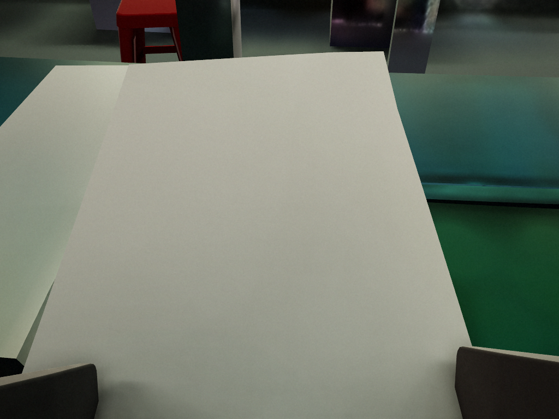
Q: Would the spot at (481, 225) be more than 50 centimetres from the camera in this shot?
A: yes
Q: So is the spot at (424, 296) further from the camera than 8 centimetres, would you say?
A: yes
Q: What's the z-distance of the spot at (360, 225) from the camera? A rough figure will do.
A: 11 centimetres
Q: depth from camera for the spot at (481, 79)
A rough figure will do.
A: 93 centimetres
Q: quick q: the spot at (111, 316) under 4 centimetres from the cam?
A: no
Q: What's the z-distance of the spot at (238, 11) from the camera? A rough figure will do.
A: 55 centimetres
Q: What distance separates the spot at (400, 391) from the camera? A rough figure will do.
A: 9 centimetres
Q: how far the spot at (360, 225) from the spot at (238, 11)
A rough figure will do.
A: 50 centimetres
